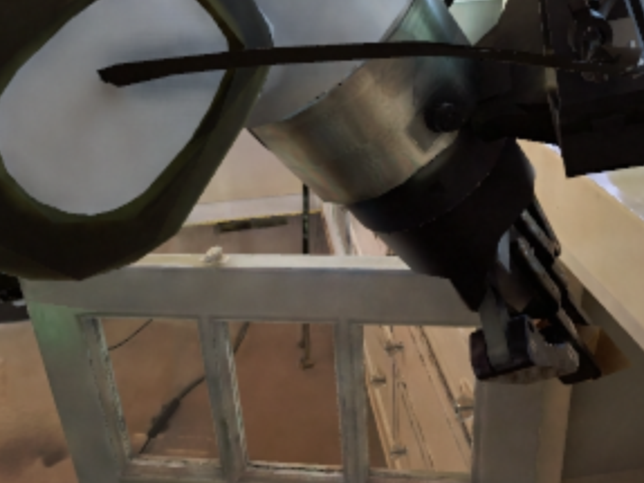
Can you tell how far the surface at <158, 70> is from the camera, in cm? about 18.2 centimeters
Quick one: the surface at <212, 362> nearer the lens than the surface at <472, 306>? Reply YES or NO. NO
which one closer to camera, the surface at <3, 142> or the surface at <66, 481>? the surface at <3, 142>
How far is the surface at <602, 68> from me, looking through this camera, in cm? about 16.9 centimeters
